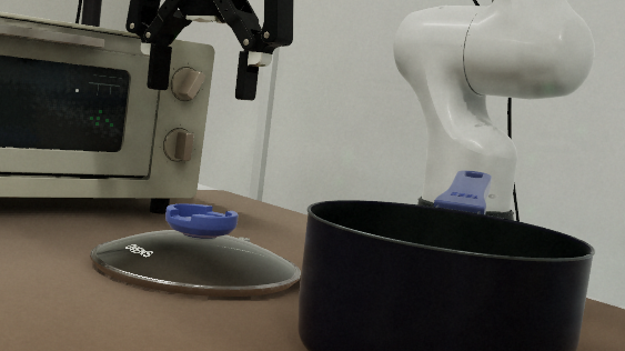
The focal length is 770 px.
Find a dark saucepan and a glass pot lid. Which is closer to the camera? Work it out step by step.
Dark saucepan: pixel (466, 316), depth: about 38.9 cm
Glass pot lid: pixel (244, 263), depth: about 59.4 cm
Comparison: 38.9 < 59.4
Answer: dark saucepan
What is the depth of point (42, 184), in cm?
76.8
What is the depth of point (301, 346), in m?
0.473
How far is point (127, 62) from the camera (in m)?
0.802
